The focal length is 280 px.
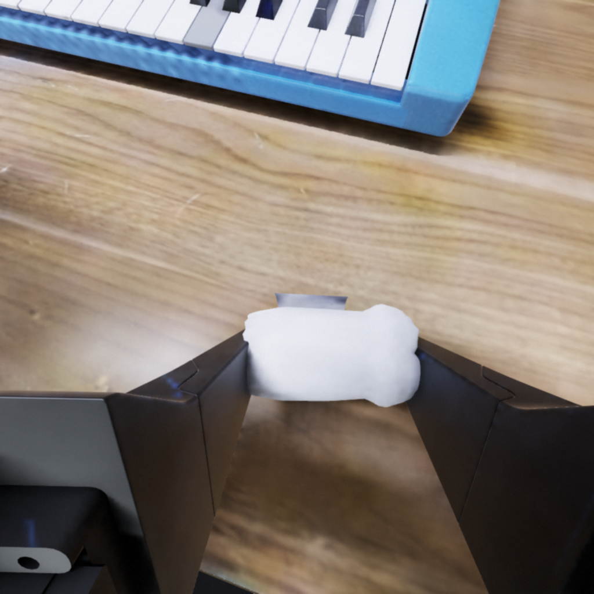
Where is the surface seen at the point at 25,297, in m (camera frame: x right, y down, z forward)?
(-0.133, 0.000, 0.137)

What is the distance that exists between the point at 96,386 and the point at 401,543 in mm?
141

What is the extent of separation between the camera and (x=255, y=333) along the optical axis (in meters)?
0.089

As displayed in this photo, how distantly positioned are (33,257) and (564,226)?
27.7 cm

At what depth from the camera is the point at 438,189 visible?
15.5cm

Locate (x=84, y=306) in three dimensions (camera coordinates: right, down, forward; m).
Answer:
(-0.103, 0.005, 0.135)

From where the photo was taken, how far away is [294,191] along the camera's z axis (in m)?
0.155

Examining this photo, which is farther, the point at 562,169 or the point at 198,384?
the point at 562,169

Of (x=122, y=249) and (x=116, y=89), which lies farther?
(x=116, y=89)

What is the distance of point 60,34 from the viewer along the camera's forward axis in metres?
0.159

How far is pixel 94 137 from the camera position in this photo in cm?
16.7

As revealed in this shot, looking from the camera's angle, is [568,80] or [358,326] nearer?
[358,326]

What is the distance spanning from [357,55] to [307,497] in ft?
0.665

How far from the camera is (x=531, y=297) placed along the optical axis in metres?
0.136

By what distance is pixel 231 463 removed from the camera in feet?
0.376

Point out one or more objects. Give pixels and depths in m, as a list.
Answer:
- small white cylinder (285, 343): 0.086 m

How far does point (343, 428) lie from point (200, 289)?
92 mm

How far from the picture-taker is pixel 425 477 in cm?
11.3
